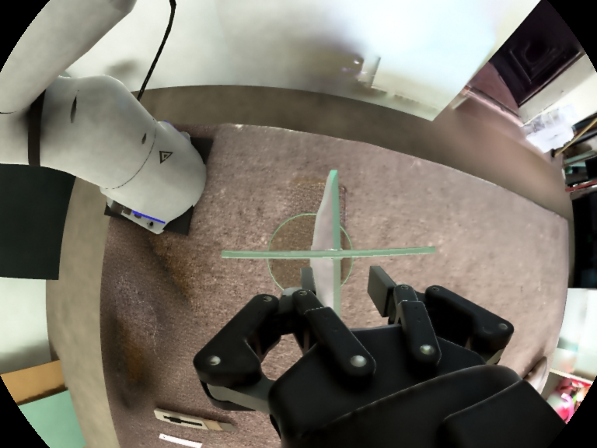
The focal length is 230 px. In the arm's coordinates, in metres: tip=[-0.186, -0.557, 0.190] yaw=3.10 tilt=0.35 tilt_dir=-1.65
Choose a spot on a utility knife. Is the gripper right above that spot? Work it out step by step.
Utility knife: at (175, 415)
Going straight down, the gripper lands at: (316, 268)
Offset right in the image ≈ -0.259 m
Offset up in the image ≈ -0.298 m
Image right, in the arm's axes = (cos(yaw), sin(yaw)) = (cos(3.10), sin(3.10)) = (-0.999, 0.042)
Image up, in the arm's axes = (-sin(yaw), cos(yaw)) = (-0.042, -0.999)
Move = offset right × image right + offset up × image up = -0.259 × (-0.999, 0.042) + (-0.298) × (-0.042, -0.999) = (0.271, 0.287) m
New position = tip + move = (-0.186, -0.557) + (0.271, 0.287) = (0.085, -0.270) m
Distance to move = √(0.271² + 0.287²) = 0.395 m
Lined up (within 0.02 m)? 0.395 ≥ 0.02, so no
